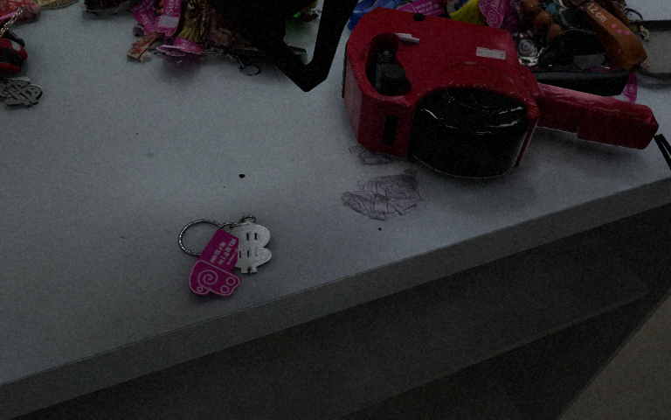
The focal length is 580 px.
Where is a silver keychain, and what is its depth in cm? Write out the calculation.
Position in the image: (203, 276)
Endpoints: (197, 259), (271, 253)
Apparent span = sqrt((271 - 197)**2 + (259 - 253)**2) = 74 px
True span ~ 4.5 cm
Distance = focal length * true span / apparent span = 580 * 4.5 / 74 = 35.3 cm
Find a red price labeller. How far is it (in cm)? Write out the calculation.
Position in the image: (436, 74)
Endpoints: (342, 76), (665, 138)
Apparent span = sqrt((665 - 342)**2 + (138 - 76)**2) = 329 px
True span ~ 23.8 cm
Distance = focal length * true span / apparent span = 580 * 23.8 / 329 = 42.0 cm
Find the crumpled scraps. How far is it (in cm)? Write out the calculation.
Position in the image: (398, 194)
Endpoints: (347, 206), (418, 188)
Apparent span = sqrt((418 - 347)**2 + (206 - 188)**2) = 73 px
True span ~ 5.3 cm
Distance = focal length * true span / apparent span = 580 * 5.3 / 73 = 42.1 cm
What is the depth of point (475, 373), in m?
1.36
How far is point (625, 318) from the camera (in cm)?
91.5
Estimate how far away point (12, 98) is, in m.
0.44
